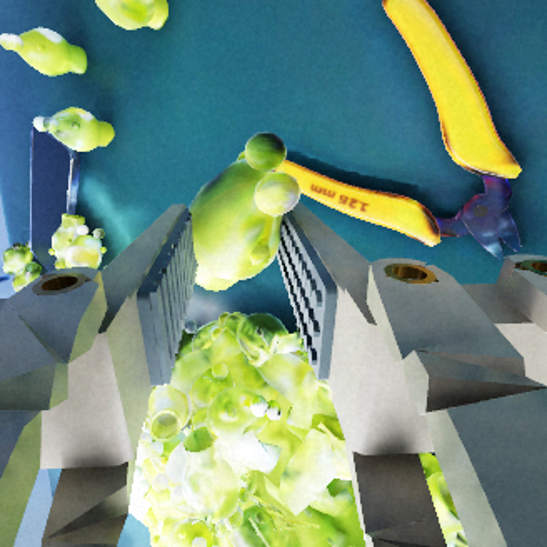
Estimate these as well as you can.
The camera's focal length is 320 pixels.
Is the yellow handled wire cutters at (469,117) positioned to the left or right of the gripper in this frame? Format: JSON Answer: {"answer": "right"}
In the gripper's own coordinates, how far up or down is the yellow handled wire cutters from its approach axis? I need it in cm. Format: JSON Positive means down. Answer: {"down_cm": -3.5}
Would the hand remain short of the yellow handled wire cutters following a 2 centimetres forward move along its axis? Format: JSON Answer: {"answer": true}
